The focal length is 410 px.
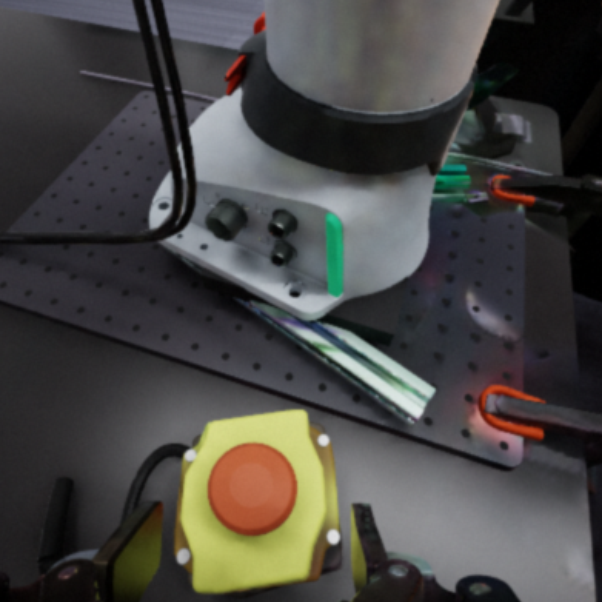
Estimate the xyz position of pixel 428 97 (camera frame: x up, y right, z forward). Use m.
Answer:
(0.095, 0.059, 0.184)

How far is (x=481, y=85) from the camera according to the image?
40.0 centimetres

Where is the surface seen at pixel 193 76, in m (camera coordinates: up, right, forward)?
(0.304, -0.145, 0.530)

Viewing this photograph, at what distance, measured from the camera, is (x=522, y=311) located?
1.110 feet

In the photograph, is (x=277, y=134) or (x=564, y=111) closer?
(x=277, y=134)

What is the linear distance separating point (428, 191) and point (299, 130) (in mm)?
100

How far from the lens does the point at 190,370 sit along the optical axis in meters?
0.324

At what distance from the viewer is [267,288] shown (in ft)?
0.951

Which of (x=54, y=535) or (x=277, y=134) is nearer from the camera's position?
(x=277, y=134)

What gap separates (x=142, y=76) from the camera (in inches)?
20.83

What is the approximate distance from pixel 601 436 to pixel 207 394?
26.3cm

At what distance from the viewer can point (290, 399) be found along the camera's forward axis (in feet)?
1.016

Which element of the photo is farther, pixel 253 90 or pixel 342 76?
pixel 253 90

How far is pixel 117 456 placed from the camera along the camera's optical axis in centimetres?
29.3

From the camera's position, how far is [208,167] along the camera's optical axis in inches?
10.14

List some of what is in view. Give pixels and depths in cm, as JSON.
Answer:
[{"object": "stop button", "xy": [237, 539], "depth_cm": 21.6}]

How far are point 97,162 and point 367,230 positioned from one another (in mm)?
328

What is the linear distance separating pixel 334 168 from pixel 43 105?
473mm
